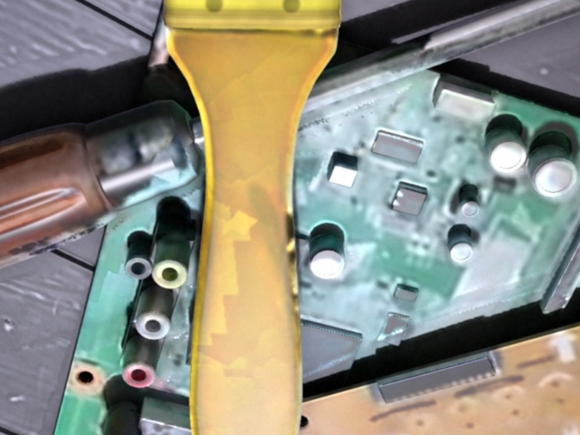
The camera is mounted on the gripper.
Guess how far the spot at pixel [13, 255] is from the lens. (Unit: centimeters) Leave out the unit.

21.6

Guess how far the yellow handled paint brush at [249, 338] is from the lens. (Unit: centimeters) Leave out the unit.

22.5

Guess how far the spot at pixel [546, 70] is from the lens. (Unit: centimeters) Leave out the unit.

22.9

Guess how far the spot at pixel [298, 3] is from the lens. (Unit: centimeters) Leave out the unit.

19.6

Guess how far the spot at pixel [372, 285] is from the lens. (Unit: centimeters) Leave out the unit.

25.0

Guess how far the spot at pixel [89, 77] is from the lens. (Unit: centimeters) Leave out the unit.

22.5

